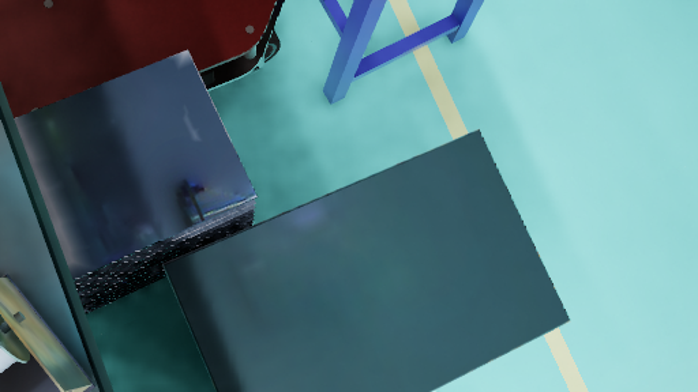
(1) Depth estimate for the dark grey-green box at x=391, y=256, please. Report lengths in centimetres. Answer in a sentence.
Solution: Relative to the camera, the dark grey-green box at x=391, y=256 sits at a depth of 90.0 centimetres.
(2) Measure the surface at x=29, y=34 to the dark grey-green box at x=391, y=256, straight line. Report lengths in centimetres. Answer in a sentence.
Solution: A string stretched from the surface at x=29, y=34 to the dark grey-green box at x=391, y=256 would measure 57.9 centimetres.
(3) Could you check which is nearer to the camera, the surface at x=29, y=34 or the surface at x=563, y=196? Answer in a sentence.
Solution: Measured from the camera, the closer of the surface at x=29, y=34 and the surface at x=563, y=196 is the surface at x=29, y=34.
(4) What distance separates the surface at x=355, y=230 from the camera? Report lengths in centimetres. Answer in a sentence.
Solution: The surface at x=355, y=230 is at a depth of 89.9 centimetres.
(5) Estimate the distance between the camera and the surface at x=556, y=315. Report lengths in centimetres. Answer in a sentence.
Solution: From the lens, the surface at x=556, y=315 is about 92.1 centimetres away.
(6) distance from camera to the surface at x=679, y=116? Report lengths in centimetres. Answer in a sentence.
Solution: The camera's distance to the surface at x=679, y=116 comes out to 144.9 centimetres.
